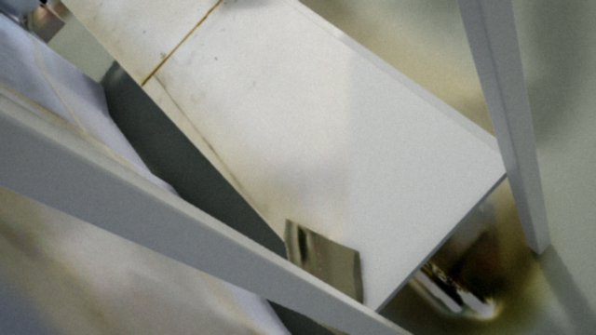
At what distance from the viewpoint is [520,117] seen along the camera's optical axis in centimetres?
78.5

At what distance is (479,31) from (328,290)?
0.359m

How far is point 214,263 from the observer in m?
0.536

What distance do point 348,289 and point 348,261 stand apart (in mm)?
49

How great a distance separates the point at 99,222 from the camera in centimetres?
41.5

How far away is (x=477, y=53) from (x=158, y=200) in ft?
1.321

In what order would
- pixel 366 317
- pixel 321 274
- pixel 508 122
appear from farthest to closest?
pixel 321 274 > pixel 366 317 > pixel 508 122

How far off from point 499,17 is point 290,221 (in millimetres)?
591

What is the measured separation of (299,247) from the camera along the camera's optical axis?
3.451ft

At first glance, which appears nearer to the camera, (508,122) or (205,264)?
(205,264)

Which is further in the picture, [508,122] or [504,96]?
[508,122]

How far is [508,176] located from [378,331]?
334 millimetres

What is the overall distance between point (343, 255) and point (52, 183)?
699 millimetres

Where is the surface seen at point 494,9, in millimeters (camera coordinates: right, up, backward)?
(192, 154, -580)

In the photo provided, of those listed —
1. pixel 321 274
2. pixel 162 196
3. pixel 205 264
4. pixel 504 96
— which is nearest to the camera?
pixel 162 196

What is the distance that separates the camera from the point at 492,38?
2.004ft

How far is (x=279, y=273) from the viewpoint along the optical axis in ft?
2.046

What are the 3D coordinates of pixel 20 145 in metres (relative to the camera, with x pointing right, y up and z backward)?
(-0.159, 0.012, -0.339)

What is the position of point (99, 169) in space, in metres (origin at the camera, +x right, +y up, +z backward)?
(-0.129, -0.002, -0.387)

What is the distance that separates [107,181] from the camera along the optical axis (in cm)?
39.7

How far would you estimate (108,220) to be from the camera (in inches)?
16.49

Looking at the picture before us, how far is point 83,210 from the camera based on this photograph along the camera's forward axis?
39.9 cm

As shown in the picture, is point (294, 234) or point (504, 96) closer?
point (504, 96)
